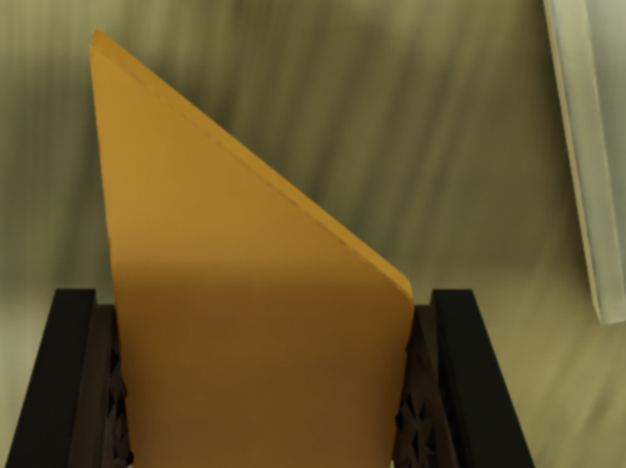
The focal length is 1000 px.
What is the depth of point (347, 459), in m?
0.11
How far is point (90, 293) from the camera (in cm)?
10.2
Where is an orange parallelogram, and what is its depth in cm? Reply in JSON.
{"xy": [266, 383], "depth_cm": 10.5}
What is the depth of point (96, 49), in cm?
8.1
